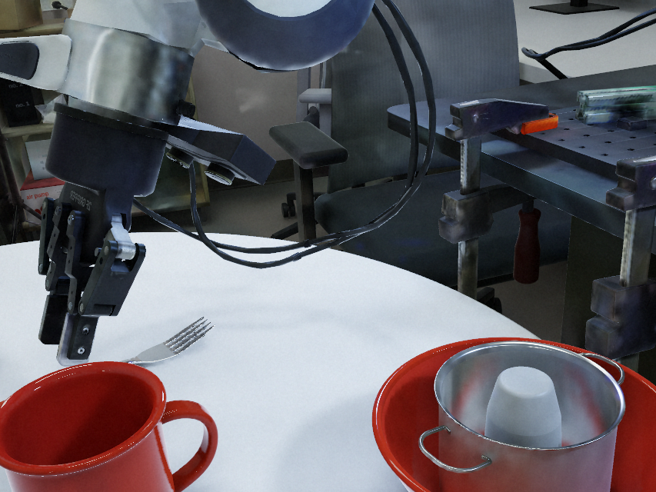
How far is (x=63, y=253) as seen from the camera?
0.494 m

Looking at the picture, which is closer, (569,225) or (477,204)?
(477,204)

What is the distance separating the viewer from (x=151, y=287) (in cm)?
66.7

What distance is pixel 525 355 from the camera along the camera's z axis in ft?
1.348

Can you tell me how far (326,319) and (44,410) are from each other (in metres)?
0.259

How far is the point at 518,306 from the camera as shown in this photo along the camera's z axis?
80.38 inches

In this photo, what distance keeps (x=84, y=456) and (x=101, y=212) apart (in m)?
0.151

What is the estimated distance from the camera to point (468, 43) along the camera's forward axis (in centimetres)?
147.8

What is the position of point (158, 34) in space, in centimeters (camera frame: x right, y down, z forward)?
(-10.6, -13.2, 43.5)

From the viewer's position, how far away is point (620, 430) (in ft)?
1.331

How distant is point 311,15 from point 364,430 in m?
0.260

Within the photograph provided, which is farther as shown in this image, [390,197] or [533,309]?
[533,309]

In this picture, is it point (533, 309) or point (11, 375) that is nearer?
point (11, 375)

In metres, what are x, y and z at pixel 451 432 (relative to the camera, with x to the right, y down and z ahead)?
(0.063, 0.095, 0.359)

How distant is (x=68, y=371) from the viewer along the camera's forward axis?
39.4 centimetres

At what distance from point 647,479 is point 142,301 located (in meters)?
0.437

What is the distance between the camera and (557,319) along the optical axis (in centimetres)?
196.5
